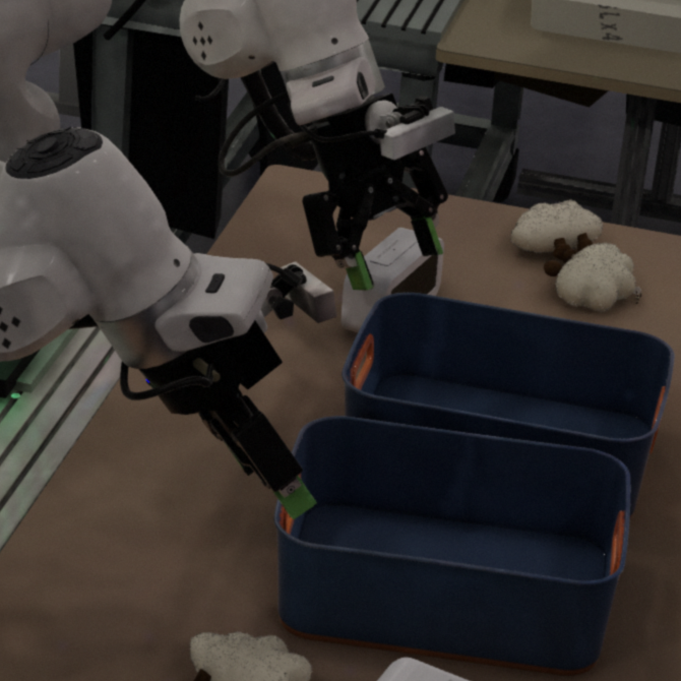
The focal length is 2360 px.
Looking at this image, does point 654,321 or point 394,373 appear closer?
point 394,373

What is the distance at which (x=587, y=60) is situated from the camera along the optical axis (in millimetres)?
3438

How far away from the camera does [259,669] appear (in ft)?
5.862

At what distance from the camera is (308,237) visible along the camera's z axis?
2.501 m

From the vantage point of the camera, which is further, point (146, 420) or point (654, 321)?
point (654, 321)

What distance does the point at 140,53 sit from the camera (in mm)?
3625

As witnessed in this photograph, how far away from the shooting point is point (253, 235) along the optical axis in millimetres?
2496

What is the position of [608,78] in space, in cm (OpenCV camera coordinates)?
(38.5, -37.6, 338.6)

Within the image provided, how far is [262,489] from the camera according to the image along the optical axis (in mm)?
2072

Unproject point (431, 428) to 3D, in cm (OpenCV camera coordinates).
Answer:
(7.7, 7.4, 199.7)

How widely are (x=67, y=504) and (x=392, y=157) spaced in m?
0.422

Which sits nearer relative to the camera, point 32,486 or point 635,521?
point 635,521

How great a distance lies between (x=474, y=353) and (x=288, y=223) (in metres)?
0.384

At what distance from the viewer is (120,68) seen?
3607 millimetres

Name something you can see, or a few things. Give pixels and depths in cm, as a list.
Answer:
- white plush toy (242, 673): 178.4 cm
- blue basket (374, 547): 198.4 cm

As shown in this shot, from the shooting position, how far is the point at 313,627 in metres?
1.877

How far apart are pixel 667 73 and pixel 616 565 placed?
1.664 m

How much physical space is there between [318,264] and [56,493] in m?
0.508
